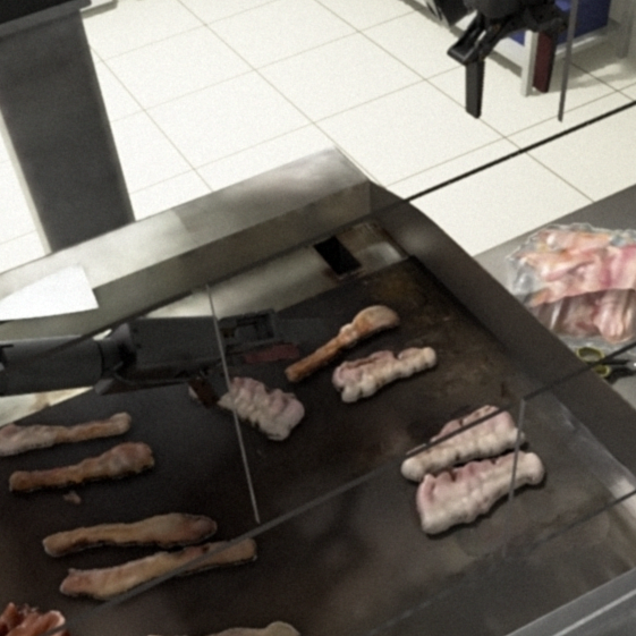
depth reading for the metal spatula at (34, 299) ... 106 cm
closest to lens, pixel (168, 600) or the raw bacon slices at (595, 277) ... pixel (168, 600)
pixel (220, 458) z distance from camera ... 94 cm
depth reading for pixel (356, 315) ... 108 cm
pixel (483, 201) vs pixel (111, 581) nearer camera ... pixel (111, 581)
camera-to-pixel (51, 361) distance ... 76 cm
